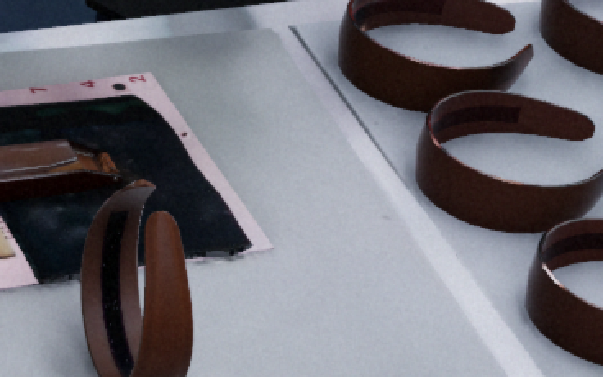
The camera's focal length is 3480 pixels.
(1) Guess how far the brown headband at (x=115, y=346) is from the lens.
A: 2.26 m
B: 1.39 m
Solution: A
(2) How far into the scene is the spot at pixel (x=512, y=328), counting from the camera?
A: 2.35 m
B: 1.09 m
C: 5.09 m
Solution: A
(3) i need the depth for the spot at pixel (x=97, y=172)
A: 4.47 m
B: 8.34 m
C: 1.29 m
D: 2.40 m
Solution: D
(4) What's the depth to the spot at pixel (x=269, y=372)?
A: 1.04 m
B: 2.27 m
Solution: B
